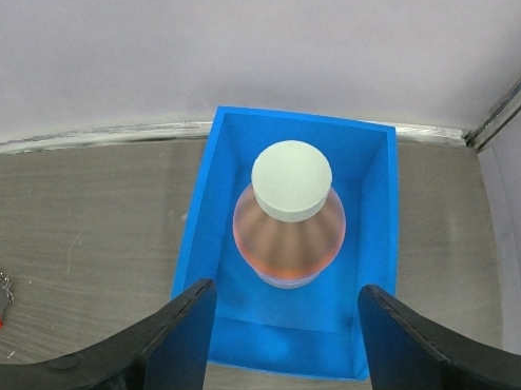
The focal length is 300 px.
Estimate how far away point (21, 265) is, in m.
0.30
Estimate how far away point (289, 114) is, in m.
0.26
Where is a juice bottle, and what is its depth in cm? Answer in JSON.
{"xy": [304, 212], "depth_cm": 12.9}
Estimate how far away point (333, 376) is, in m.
0.23
